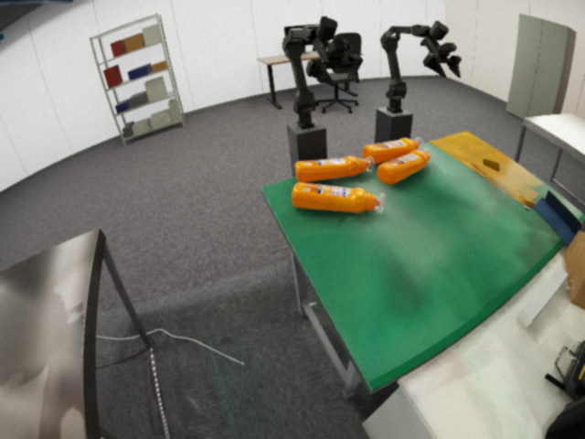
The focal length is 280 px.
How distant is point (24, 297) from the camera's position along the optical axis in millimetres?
654

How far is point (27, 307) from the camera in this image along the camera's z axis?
2.041ft

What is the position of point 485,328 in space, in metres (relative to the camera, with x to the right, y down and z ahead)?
(0.479, 0.271, 0.539)

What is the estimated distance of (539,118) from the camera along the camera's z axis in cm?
142.3

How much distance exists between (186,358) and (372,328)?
3.659ft

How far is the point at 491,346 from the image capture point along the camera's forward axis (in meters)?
0.502

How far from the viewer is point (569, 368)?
1.209ft

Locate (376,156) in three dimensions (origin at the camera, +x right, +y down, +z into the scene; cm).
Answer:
(33.4, -25.0, 106.2)

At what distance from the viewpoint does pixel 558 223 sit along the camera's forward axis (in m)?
0.702

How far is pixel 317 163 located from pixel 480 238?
0.629m

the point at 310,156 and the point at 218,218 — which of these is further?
the point at 218,218

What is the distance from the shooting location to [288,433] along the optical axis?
96.7 centimetres

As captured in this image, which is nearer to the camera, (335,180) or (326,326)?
(335,180)

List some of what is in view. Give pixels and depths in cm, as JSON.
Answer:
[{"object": "yellow sheet", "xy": [488, 165], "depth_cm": 92.3}, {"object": "dark blue folded stand", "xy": [566, 225], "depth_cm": 67.2}, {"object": "orange bottle", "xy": [342, 198], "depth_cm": 85.7}]

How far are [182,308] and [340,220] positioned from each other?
1159 mm

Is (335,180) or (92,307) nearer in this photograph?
(92,307)

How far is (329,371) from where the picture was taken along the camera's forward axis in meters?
1.178

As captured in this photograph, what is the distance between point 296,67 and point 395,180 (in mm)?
620
